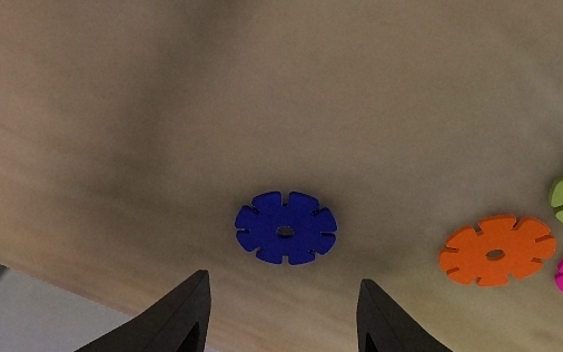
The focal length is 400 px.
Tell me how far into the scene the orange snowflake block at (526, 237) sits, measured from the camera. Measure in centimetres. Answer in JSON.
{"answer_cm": 12.3}

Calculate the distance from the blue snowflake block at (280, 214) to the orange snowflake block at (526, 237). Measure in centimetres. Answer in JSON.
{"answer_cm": 7.4}

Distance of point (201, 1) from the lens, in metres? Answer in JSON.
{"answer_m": 0.088}

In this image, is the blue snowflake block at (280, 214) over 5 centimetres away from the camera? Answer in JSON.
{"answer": true}

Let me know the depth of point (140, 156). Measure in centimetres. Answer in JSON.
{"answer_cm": 11.5}

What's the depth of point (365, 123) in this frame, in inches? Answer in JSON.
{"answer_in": 4.1}

